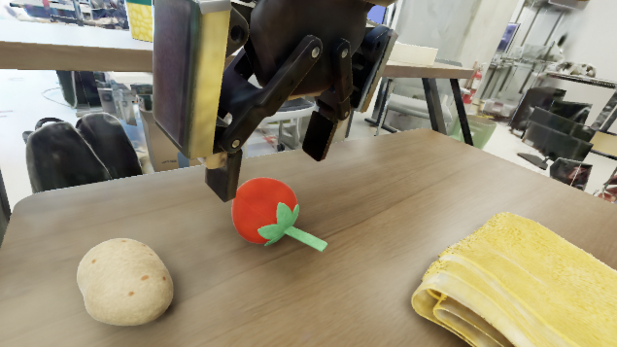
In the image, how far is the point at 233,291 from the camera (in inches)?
6.84

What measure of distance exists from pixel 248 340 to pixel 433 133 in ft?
1.708

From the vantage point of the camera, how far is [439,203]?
1.000 ft

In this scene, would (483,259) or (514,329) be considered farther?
(483,259)

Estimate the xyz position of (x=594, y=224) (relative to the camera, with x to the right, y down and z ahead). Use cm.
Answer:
(34.3, 6.1, 31.3)

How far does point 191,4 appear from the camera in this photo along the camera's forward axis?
77 mm

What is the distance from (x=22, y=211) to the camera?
0.208 metres

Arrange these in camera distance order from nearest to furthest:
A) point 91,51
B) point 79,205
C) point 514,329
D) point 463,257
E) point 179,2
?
point 179,2 → point 514,329 → point 91,51 → point 463,257 → point 79,205

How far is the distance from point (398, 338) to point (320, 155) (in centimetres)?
13.6

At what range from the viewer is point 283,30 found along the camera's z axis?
4.31 inches

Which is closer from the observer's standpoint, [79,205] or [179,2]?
[179,2]

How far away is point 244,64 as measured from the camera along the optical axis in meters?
0.133

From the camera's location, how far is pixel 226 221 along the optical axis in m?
0.231

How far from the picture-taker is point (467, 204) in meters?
0.312

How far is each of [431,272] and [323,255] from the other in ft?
0.264

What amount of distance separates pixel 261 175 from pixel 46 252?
0.609 feet

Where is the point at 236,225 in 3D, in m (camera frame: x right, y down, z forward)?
(-0.054, 0.039, 0.195)
